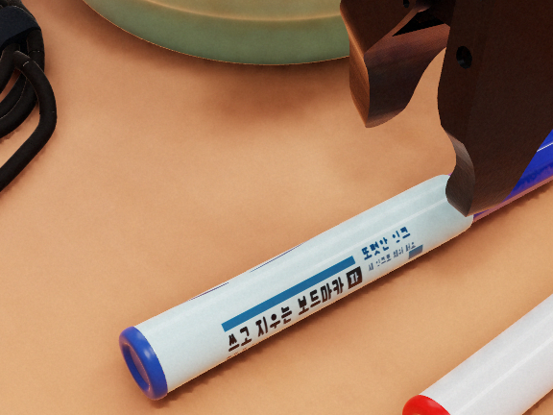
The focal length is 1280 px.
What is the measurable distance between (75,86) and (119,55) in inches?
0.72

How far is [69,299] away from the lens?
33.1 centimetres

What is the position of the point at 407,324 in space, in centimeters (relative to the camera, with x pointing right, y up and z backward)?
(3.3, -3.0, -32.7)

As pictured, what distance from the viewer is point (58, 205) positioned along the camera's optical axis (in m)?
0.35

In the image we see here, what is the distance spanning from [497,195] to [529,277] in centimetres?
4.7

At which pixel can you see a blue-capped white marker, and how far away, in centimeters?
[249,312], 30.9 centimeters

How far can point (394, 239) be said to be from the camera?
325mm

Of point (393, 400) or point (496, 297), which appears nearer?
point (393, 400)

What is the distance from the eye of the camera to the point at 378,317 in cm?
32.8

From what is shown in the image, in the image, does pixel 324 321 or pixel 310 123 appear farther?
pixel 310 123

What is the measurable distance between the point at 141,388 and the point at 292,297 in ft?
0.14

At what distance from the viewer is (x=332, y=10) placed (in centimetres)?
35.9

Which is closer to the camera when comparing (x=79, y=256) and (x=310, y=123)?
(x=79, y=256)

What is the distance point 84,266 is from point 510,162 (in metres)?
0.12

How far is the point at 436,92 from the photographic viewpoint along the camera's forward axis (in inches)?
15.02

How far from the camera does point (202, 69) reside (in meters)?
0.39

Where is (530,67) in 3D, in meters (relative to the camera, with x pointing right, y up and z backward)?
(0.055, 0.030, -0.275)

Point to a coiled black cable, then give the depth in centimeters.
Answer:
(4, 27), 38.0 centimeters

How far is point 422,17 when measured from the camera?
284mm
